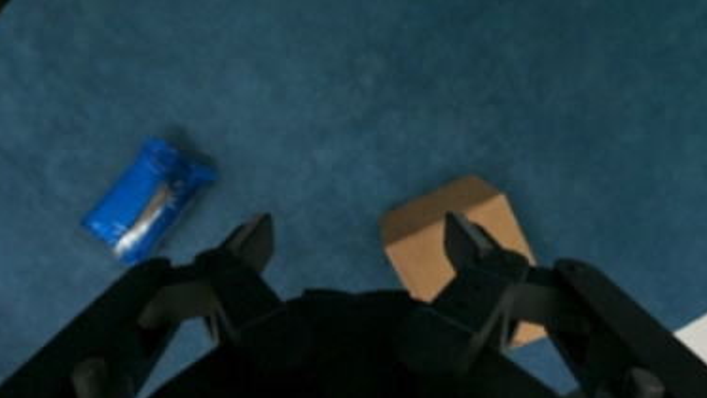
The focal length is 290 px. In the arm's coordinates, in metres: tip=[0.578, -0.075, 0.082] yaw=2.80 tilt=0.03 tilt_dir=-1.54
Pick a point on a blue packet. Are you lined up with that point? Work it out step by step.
Blue packet: at (165, 198)
Going straight down, the gripper lands at: (359, 175)
Error right in the image ≈ -0.155 m
Error up in the image ≈ -0.008 m
Image right, in the arm's axes = (cos(yaw), sin(yaw)) = (cos(2.80), sin(2.80)) = (-0.942, 0.335)
Image up, in the arm's axes = (-sin(yaw), cos(yaw)) = (-0.335, -0.942)
Move = error right × image right + error up × image up = -0.155 × (-0.942, 0.335) + (-0.008) × (-0.335, -0.942) = (0.149, -0.044) m
Goal = tip + move = (0.578, -0.075) + (0.149, -0.044) = (0.727, -0.119) m
Distance to move = √(0.149² + (-0.044)²) = 0.155 m
Lined up (within 0.02 m)? 0.155 ≥ 0.02, so no
